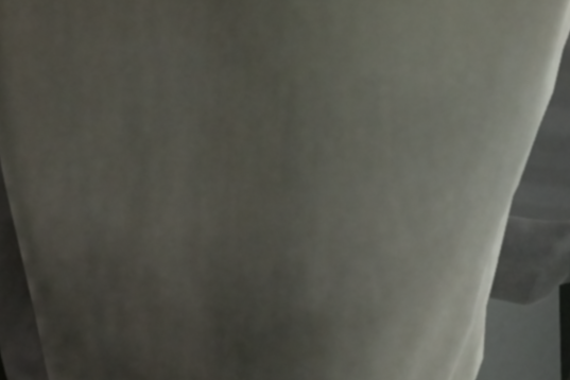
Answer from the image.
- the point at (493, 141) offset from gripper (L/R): right: 2.9 centimetres
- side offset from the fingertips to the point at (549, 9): right: 3.5 centimetres
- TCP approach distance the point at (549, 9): 1.7 centimetres
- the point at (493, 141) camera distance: 10.5 centimetres
